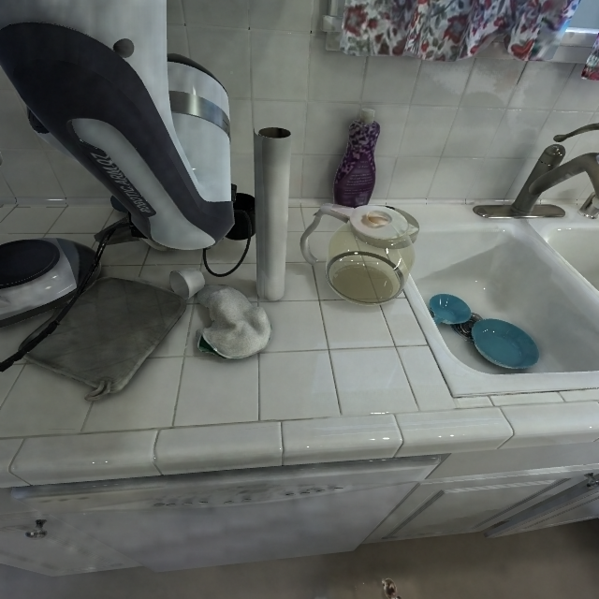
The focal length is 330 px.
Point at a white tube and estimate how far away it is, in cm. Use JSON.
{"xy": [275, 236], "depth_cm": 50.5}
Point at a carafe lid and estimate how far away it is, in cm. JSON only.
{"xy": [383, 216], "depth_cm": 55.6}
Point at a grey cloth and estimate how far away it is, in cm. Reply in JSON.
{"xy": [83, 338], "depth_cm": 50.3}
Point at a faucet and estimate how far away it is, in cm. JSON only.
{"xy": [547, 172], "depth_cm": 76.5}
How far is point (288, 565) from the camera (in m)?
1.056
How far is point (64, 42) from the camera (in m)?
0.139
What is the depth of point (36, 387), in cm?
45.9
